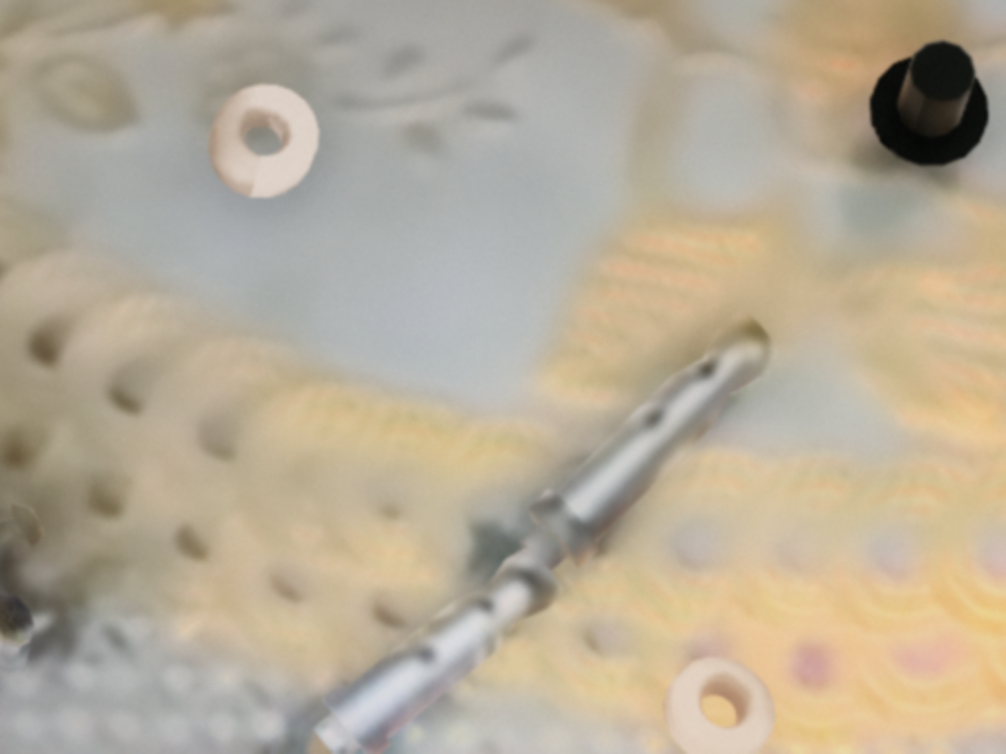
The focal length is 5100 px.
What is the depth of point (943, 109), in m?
0.587
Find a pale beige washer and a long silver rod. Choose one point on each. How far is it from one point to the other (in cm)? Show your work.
Pale beige washer: at (223, 150), depth ~ 59.6 cm
Long silver rod: at (661, 437), depth ~ 58.1 cm
Offset in the image plane ~ 6.0 cm
Depth offset = 59.6 - 58.1 = 1.5 cm
Total distance = sqrt(offset in the image plane**2 + depth offset**2) = sqrt(6.0**2 + 1.5**2) = 6.2 cm
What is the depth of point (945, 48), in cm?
58.6
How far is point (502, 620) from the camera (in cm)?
57.5
